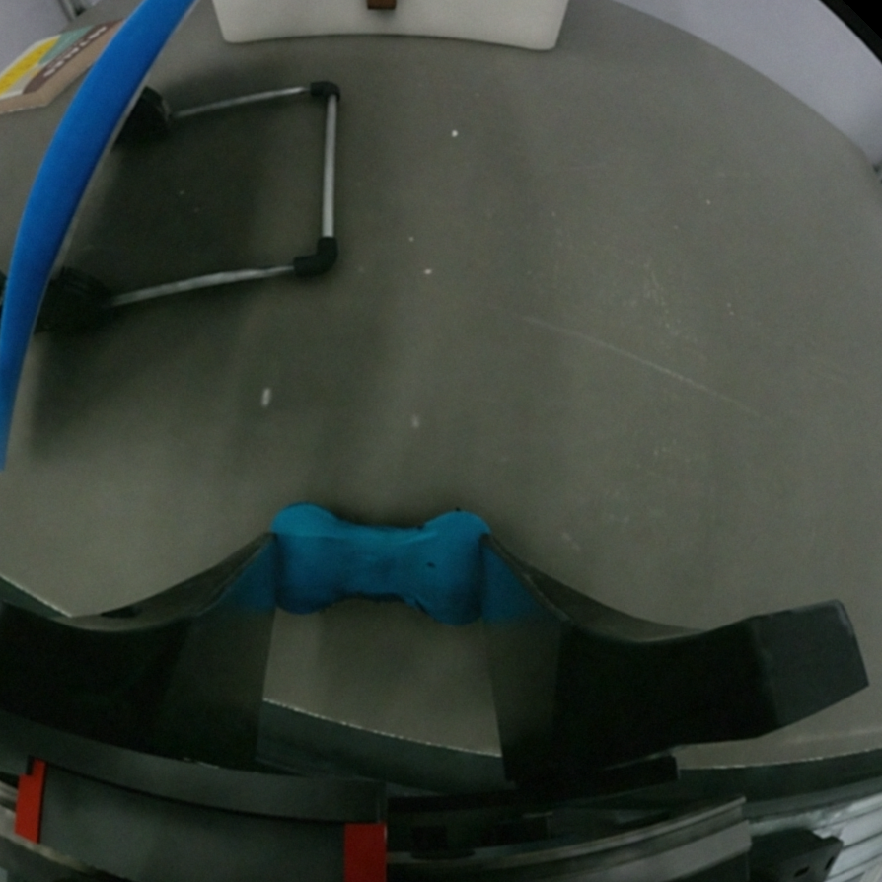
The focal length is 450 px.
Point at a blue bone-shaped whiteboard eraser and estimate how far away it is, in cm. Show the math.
Pixel: (446, 573)
Edge pixels: (277, 553), (479, 568)
Apparent span = sqrt((479 - 277)^2 + (568 - 553)^2) = 203 px
Actual span ≈ 6.5 cm
Depth = focal length * actual span / apparent span = 450 * 6.5 / 203 = 14.4 cm
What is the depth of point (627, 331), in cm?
18.5
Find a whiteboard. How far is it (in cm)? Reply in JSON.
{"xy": [57, 203], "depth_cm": 2.8}
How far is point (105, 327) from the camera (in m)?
0.18
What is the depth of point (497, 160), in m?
0.20
